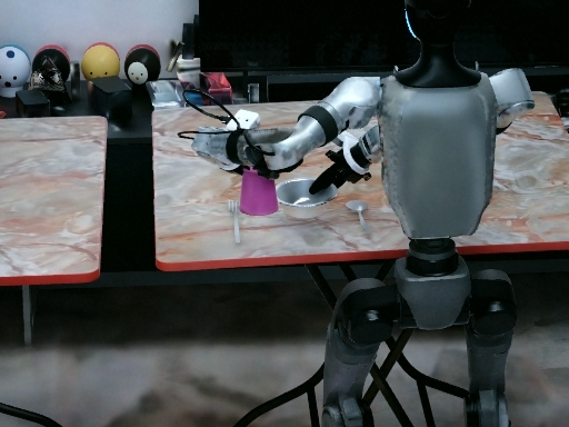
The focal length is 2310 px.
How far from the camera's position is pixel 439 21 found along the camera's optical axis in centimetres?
415.0

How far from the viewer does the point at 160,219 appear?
14.846ft

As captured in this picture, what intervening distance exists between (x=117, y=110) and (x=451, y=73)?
5.313ft

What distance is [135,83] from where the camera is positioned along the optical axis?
5.72 m

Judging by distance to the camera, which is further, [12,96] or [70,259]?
[12,96]

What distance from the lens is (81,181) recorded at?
15.504 feet

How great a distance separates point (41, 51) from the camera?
5.69 meters

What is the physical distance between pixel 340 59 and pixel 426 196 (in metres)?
1.57

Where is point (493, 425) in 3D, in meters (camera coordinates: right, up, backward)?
(0.407, -0.411, -4.489)

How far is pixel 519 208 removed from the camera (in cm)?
451.7

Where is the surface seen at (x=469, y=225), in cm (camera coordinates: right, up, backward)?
(33.3, -2.1, -416.3)

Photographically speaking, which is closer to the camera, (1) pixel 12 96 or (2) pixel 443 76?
(2) pixel 443 76

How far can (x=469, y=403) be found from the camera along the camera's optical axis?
14.790ft

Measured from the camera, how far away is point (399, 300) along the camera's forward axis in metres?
4.25

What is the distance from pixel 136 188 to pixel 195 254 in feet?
3.73

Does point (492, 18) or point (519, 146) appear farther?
point (492, 18)

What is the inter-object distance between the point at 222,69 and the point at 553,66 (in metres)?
0.81
